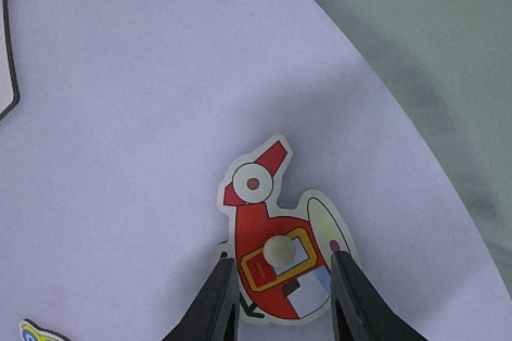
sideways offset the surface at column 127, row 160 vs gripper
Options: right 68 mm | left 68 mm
left 68 mm
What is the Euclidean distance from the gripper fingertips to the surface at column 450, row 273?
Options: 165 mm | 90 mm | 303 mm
90 mm
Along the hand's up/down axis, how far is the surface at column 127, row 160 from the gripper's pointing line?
up 16 mm
